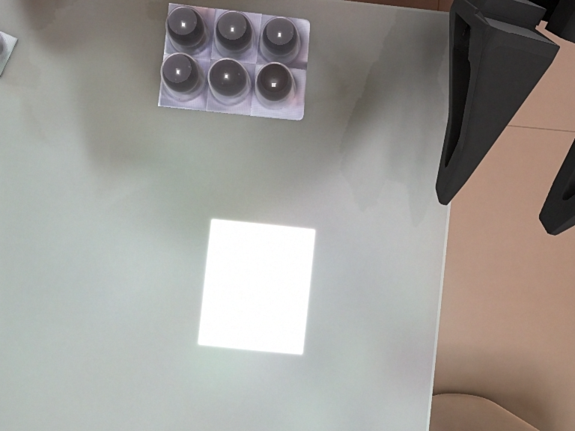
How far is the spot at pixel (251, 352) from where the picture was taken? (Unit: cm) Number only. 27.3
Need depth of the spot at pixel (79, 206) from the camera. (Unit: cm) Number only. 27.2
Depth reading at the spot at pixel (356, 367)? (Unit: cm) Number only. 27.4
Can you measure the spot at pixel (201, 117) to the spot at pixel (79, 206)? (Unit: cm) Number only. 9.7
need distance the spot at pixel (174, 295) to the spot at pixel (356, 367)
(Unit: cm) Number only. 12.6
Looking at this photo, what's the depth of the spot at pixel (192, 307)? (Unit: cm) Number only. 27.3
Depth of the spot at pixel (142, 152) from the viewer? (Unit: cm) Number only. 27.3
